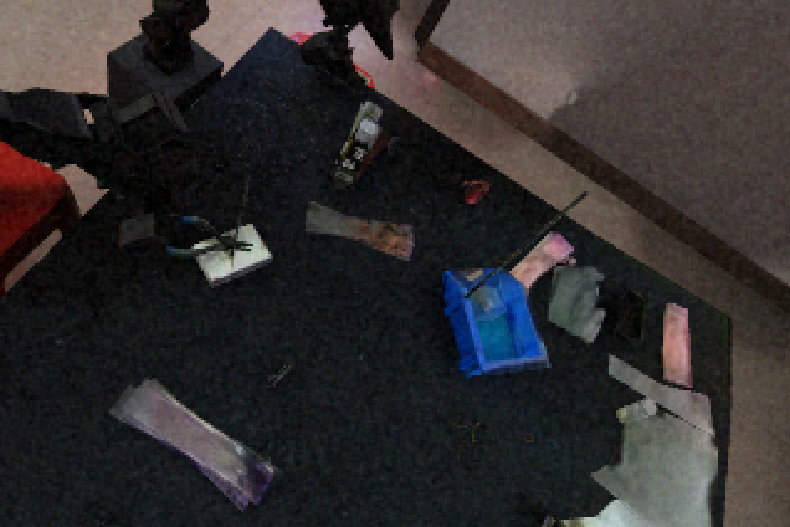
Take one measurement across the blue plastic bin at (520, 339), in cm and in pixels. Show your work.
Real span ≈ 14.4 cm
Edge pixels: (452, 330), (533, 310)
Span in pixels = √((533 - 452)² + (330 - 310)²) = 83 px
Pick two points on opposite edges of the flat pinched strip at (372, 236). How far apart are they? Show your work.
Real span ≈ 19.9 cm
Edge pixels: (308, 211), (411, 252)
Span in pixels = √((411 - 308)² + (252 - 211)²) = 111 px
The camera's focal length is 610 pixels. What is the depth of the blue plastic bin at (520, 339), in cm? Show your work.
Depth = focal length × real span / span in pixels = 610 × 14.4 / 83 = 105.8 cm
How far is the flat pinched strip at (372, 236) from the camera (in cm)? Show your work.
Depth = focal length × real span / span in pixels = 610 × 19.9 / 111 = 109.4 cm
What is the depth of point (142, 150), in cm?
73.3
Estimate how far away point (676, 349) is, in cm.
122.7
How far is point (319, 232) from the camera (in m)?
1.051
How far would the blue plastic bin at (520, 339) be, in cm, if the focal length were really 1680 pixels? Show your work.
Depth = focal length × real span / span in pixels = 1680 × 14.4 / 83 = 291.5 cm
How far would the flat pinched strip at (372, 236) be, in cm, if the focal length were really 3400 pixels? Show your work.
Depth = focal length × real span / span in pixels = 3400 × 19.9 / 111 = 609.5 cm
